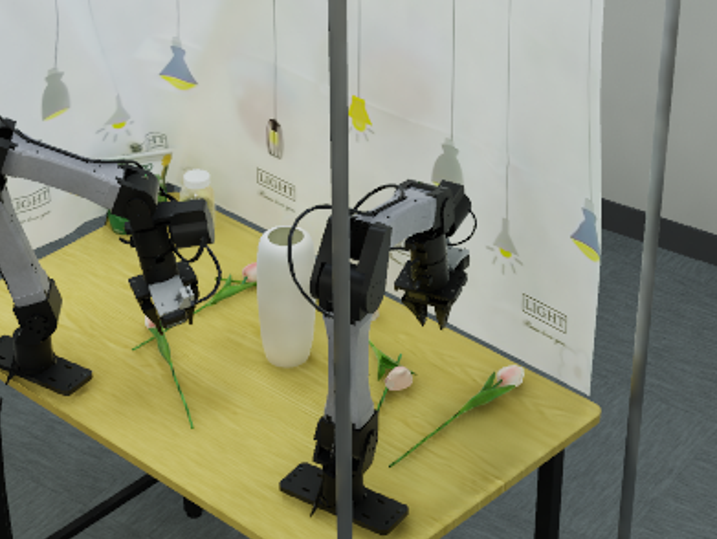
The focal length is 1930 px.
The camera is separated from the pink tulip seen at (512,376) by 10.4 feet.
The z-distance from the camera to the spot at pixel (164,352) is 10.7 feet.
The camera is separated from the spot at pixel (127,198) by 9.9 feet.
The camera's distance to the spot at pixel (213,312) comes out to 11.1 feet.
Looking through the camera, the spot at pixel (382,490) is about 9.7 feet away.
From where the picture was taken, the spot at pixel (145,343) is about 10.8 feet away.
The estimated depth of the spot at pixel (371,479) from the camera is 9.8 feet.
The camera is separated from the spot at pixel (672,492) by 13.5 feet.
